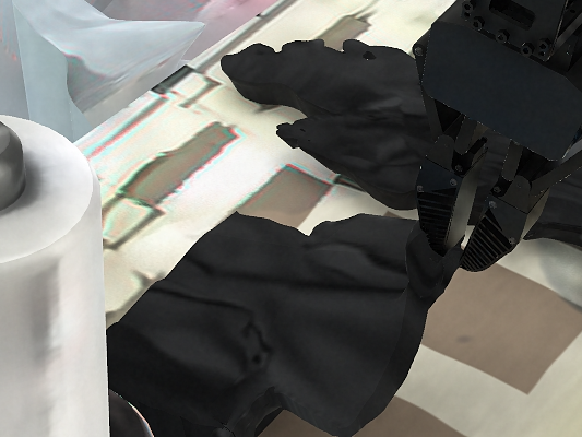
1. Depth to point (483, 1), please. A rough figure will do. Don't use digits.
fifty-nine centimetres
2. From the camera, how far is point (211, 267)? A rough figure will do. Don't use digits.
eighty-two centimetres
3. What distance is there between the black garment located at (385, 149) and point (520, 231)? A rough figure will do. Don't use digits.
twenty-eight centimetres
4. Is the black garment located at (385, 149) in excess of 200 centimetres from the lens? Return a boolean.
false
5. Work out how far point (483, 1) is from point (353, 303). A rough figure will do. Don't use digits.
twenty-one centimetres
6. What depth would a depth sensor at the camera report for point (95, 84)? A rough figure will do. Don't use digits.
one hundred twenty-five centimetres
